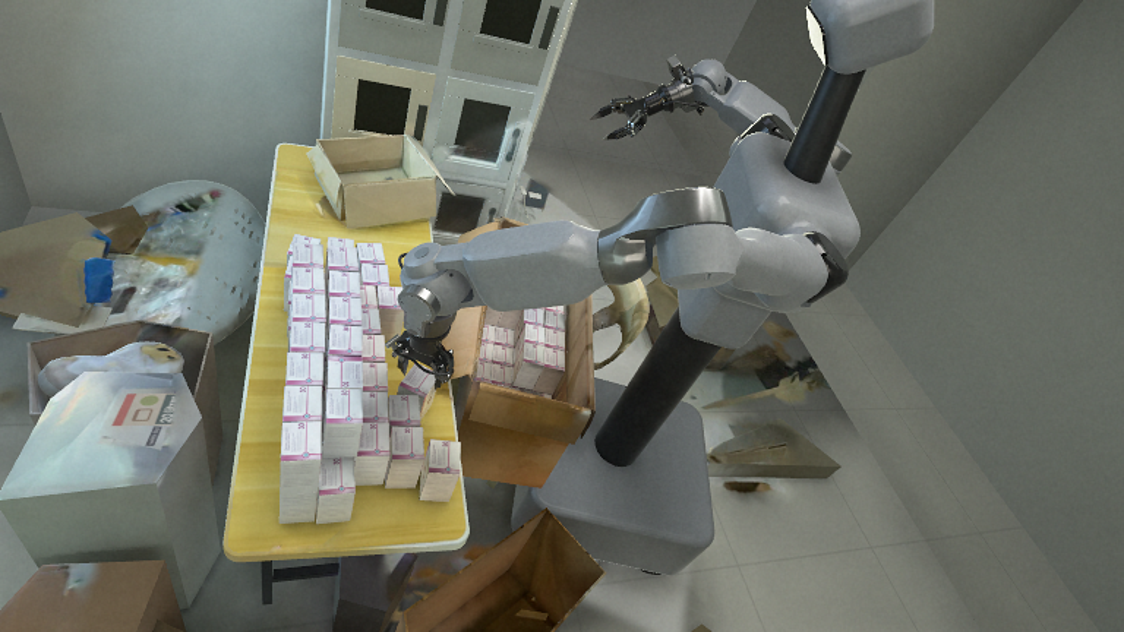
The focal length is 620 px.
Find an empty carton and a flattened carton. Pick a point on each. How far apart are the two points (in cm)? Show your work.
Empty carton: at (350, 179), depth ~ 155.9 cm
Flattened carton: at (57, 283), depth ~ 141.3 cm
Difference in the image plane ~ 67.2 cm
Depth difference = 155.9 - 141.3 = 14.6 cm
Total distance = sqrt(difference in the image plane**2 + depth difference**2) = sqrt(67.2**2 + 14.6**2) = 68.8 cm
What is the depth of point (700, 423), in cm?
189.5
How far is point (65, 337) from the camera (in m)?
1.262
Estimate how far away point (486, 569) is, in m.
1.445
